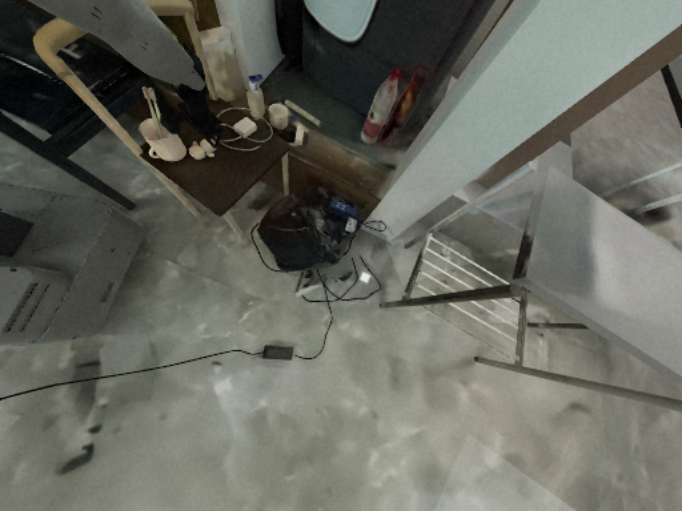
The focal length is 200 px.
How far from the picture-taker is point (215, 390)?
0.872 meters

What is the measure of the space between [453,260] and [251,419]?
1413 mm

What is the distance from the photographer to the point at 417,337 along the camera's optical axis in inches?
45.22

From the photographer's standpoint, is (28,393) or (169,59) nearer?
(169,59)

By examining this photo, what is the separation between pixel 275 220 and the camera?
87.8cm

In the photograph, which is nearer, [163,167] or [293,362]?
[163,167]

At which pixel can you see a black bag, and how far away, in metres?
(287, 234), 0.871 metres

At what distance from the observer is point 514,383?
120.4 cm

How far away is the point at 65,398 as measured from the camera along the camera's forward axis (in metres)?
0.763

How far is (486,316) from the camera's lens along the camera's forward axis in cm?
129.5

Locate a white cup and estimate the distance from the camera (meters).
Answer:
(176,151), 0.651 meters

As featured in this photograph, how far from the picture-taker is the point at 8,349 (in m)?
0.765

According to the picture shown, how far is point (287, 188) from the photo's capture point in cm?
107.4

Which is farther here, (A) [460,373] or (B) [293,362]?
(A) [460,373]

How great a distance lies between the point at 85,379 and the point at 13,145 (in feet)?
3.817

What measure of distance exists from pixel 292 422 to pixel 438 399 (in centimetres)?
75.5

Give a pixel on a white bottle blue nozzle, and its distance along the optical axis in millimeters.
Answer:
[256, 99], 855 millimeters

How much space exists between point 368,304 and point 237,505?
3.132 feet

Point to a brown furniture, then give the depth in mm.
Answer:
(213, 173), 697 mm

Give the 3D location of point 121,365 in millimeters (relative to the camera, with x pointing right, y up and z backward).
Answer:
(-891, -447, -826)

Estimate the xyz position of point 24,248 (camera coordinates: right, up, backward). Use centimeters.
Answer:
(-103.7, 2.4, -66.6)
